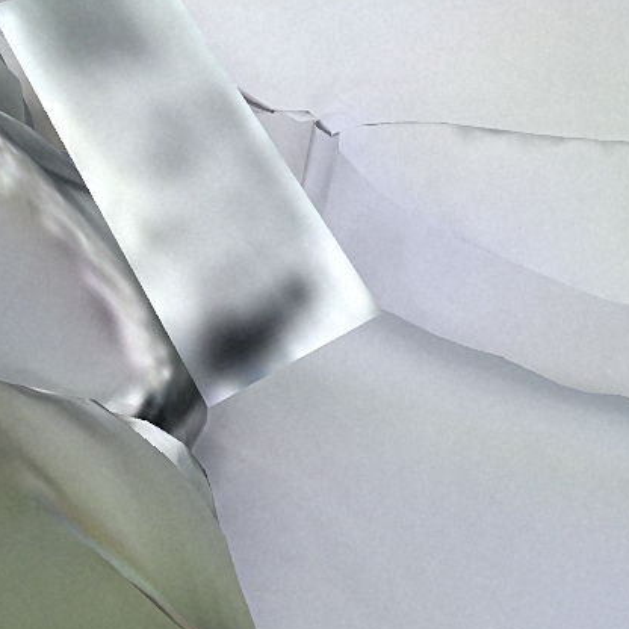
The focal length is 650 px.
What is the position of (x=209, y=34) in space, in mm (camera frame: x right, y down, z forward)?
(-36, -95, 208)

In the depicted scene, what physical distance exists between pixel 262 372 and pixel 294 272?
20 mm

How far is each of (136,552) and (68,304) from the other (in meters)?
0.058

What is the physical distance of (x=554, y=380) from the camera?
0.210 metres

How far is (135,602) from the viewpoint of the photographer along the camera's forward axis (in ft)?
0.234

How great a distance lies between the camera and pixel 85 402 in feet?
0.302

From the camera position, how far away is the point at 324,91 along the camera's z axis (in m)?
0.201

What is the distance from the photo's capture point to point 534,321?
197mm

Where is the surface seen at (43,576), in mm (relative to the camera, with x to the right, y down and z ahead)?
(-28, 27, 66)

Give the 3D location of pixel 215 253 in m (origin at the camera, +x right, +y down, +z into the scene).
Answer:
(-0.017, -0.010, 0.104)

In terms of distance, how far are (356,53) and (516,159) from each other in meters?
0.059

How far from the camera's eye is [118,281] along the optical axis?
12.7cm

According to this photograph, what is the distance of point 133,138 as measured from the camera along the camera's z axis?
0.314 feet

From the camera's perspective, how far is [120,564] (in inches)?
2.57

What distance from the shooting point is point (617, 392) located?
0.211 meters

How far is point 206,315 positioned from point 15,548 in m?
0.044
